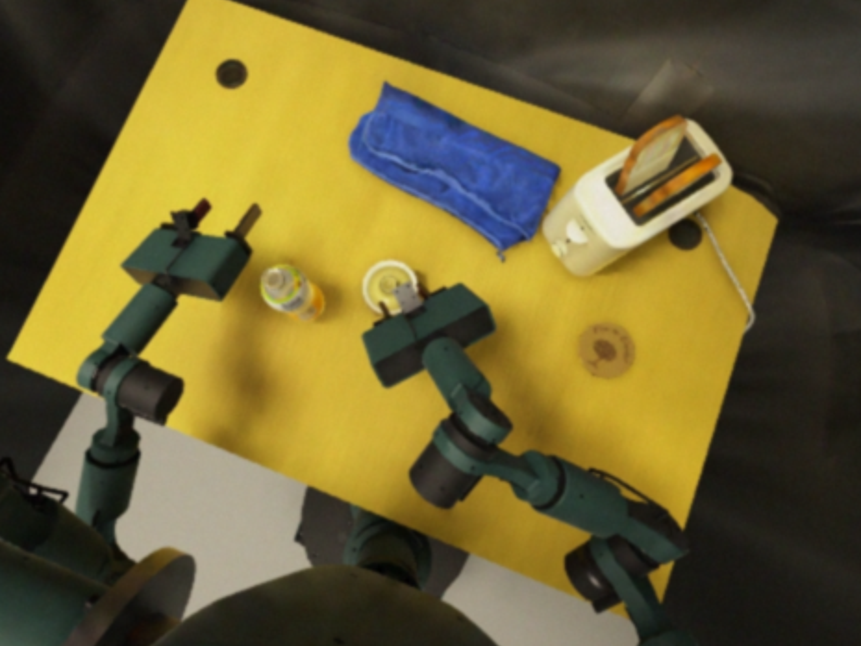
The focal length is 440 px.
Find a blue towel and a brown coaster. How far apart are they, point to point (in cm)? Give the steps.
Blue towel: pixel (502, 173), depth ~ 76.6 cm
Brown coaster: pixel (617, 356), depth ~ 75.0 cm
Offset across the image ~ 37.3 cm
Depth offset = 76.6 - 75.0 = 1.6 cm
Straight-line distance = sqrt(offset across the image**2 + depth offset**2) = sqrt(37.3**2 + 1.6**2) = 37.3 cm
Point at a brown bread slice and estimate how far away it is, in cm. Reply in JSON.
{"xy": [639, 171], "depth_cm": 63.2}
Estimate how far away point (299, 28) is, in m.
0.84
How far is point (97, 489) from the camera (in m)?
0.53
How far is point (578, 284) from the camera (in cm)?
77.1
